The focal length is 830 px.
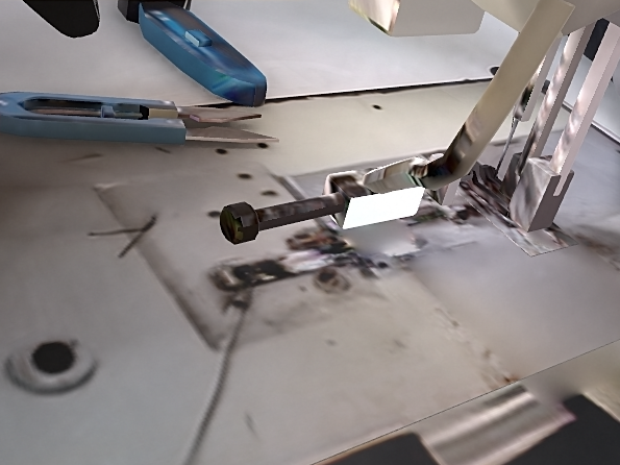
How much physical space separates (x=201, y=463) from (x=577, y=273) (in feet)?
0.544

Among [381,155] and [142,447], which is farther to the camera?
[381,155]

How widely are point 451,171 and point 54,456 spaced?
0.128 m

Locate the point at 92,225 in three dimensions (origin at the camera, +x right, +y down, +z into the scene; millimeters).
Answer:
(-69, -2, 267)

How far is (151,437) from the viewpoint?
20.5cm

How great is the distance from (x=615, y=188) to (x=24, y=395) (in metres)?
0.268

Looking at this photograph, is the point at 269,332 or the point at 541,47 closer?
the point at 541,47

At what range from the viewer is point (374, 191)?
282 millimetres

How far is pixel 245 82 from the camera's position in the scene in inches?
13.67

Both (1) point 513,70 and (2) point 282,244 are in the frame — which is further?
(2) point 282,244

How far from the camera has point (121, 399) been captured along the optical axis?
21.3 cm

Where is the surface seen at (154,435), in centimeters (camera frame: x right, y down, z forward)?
(-3.8, 4.9, 20.6)

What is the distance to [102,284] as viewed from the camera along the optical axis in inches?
9.67

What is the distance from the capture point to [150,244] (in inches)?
10.44

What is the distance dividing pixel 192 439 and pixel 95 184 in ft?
0.369

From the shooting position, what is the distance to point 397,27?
0.250 meters

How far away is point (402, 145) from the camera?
357 millimetres

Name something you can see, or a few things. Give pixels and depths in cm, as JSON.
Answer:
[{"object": "blue thread snips", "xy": [18, 105], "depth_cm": 30.1}]
